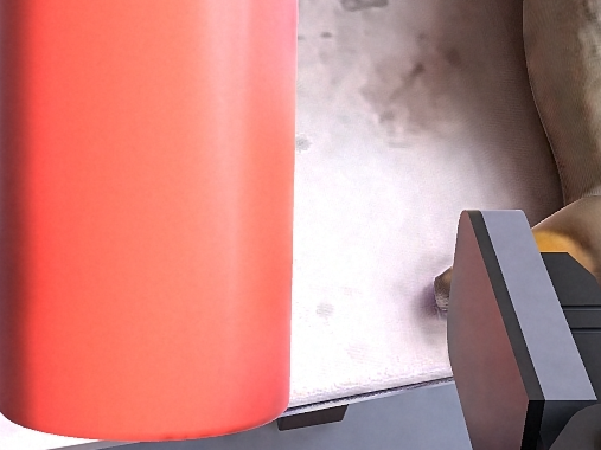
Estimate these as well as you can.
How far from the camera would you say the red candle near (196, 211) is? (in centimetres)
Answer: Approximately 16 centimetres.
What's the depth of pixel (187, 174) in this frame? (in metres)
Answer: The camera is 0.16 metres from pixel (187, 174).
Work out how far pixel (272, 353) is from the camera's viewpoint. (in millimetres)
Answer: 172 millimetres, roughly.
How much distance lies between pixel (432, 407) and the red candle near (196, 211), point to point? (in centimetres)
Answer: Just about 71 centimetres.
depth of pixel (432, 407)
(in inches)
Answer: That's 34 inches.
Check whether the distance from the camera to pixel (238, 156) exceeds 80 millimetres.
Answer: Yes
